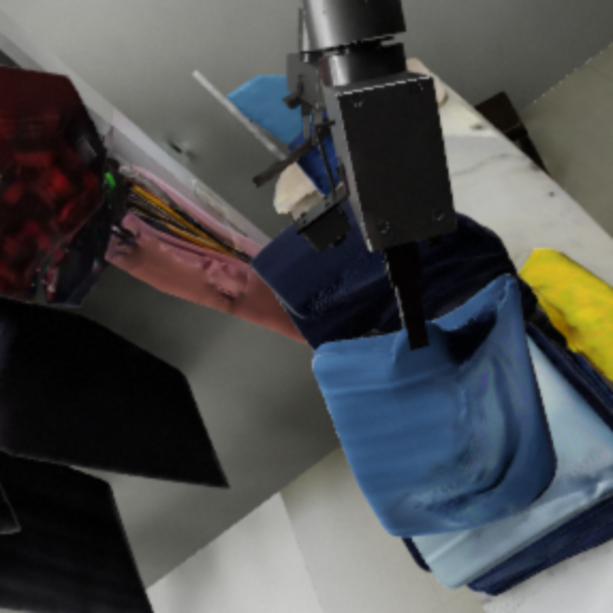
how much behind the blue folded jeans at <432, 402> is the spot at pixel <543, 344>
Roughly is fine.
0.2 m
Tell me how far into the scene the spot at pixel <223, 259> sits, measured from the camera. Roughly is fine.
1.3 m
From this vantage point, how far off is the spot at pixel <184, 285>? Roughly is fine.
1.3 m
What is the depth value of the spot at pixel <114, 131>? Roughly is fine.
1.3 m
